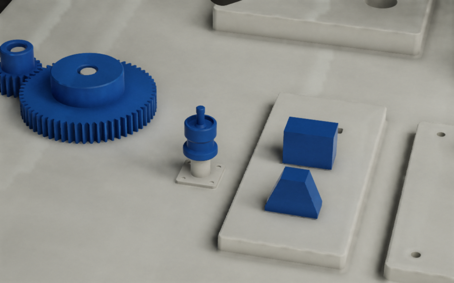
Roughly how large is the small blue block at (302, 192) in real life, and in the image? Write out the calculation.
True span ≈ 1.9 cm
Edge pixels: (272, 188), (320, 195)
Apparent span = √((320 − 272)² + (195 − 188)²) = 49 px
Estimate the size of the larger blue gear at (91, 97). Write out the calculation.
True span ≈ 6.2 cm
Edge pixels: (19, 102), (156, 94)
Apparent span = √((156 − 19)² + (102 − 94)²) = 137 px
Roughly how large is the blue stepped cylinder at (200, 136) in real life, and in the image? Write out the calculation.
True span ≈ 2.3 cm
Edge pixels: (200, 105), (200, 160)
Apparent span = 160 − 105 = 55 px
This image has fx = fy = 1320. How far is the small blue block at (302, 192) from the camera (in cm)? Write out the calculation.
Depth = focal length × true span ÷ apparent span = 1320 × 1.9 ÷ 49 = 51.2 cm
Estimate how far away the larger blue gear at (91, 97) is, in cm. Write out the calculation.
Depth = focal length × true span ÷ apparent span = 1320 × 6.2 ÷ 137 = 59.7 cm
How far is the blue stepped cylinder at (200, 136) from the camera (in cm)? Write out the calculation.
Depth = focal length × true span ÷ apparent span = 1320 × 2.3 ÷ 55 = 55.2 cm
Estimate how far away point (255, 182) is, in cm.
54.1
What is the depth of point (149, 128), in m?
0.591
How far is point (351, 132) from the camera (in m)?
0.575
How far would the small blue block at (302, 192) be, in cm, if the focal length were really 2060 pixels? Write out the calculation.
Depth = focal length × true span ÷ apparent span = 2060 × 1.9 ÷ 49 = 79.9 cm
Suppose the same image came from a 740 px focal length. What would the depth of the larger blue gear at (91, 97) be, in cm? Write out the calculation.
Depth = focal length × true span ÷ apparent span = 740 × 6.2 ÷ 137 = 33.5 cm
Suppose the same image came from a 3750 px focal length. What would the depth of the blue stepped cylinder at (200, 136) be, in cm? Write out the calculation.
Depth = focal length × true span ÷ apparent span = 3750 × 2.3 ÷ 55 = 156.8 cm
